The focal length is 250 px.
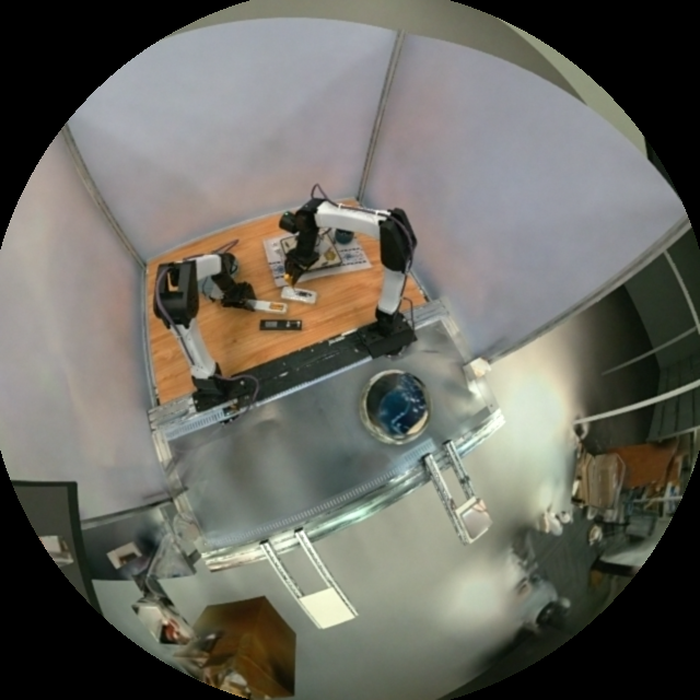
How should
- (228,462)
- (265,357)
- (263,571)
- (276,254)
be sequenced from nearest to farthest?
(228,462) < (265,357) < (276,254) < (263,571)

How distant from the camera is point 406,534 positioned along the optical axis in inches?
50.96

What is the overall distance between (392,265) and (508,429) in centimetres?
179.7

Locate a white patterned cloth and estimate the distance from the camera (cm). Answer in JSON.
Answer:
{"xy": [350, 251], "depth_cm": 103.4}

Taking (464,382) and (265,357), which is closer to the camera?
(265,357)

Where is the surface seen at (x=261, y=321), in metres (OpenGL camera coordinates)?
(-0.311, 0.102, -0.845)

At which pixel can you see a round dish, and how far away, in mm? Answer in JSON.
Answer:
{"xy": [364, 422], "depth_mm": 743}

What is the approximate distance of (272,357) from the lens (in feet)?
2.69

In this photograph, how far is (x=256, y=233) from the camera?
1.01m

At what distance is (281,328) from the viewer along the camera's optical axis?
847 millimetres

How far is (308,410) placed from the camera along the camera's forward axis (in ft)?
2.53

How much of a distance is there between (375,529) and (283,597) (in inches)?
31.67

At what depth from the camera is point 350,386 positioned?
0.82 metres

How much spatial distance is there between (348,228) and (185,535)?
3.181 ft

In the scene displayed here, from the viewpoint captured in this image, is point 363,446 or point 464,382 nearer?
point 363,446

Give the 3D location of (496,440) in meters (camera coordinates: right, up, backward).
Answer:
(1.116, -0.690, -1.608)

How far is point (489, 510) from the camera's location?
1.40 m

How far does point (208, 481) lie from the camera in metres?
0.63

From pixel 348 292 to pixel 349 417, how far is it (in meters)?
0.47
